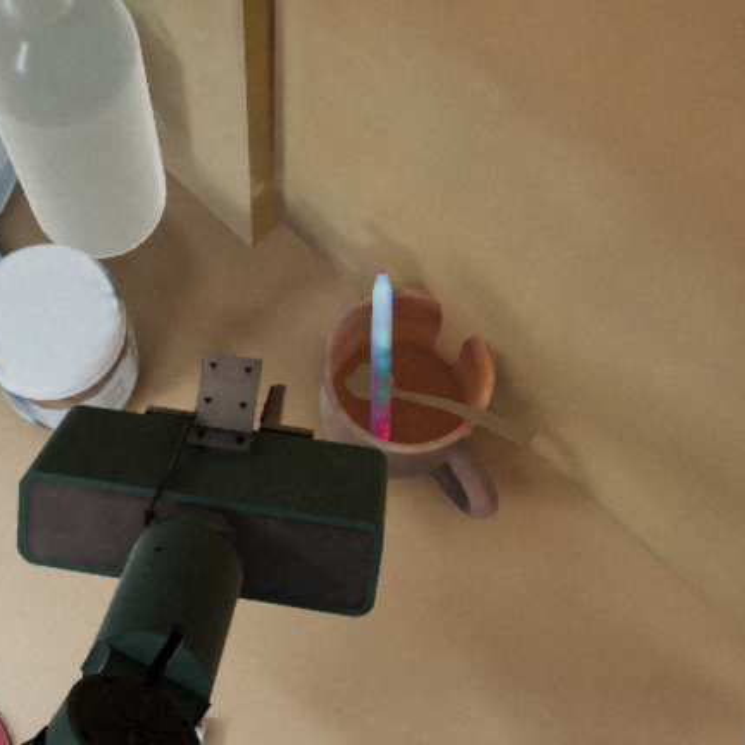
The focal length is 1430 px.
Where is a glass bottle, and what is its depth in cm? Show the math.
Location: (106, 162)
Edge pixels: (2, 137), (151, 109)
Size in pixels = sqrt((151 - 2)**2 + (137 - 109)**2) = 152 px
True size ~ 8.2 cm
Distance = focal length * true size / size in pixels = 1430 * 8.2 / 152 = 77.1 cm
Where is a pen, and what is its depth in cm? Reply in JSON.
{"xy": [380, 385], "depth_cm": 79.5}
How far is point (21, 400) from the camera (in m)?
0.787
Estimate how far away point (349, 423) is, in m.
0.751
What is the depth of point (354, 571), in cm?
59.2
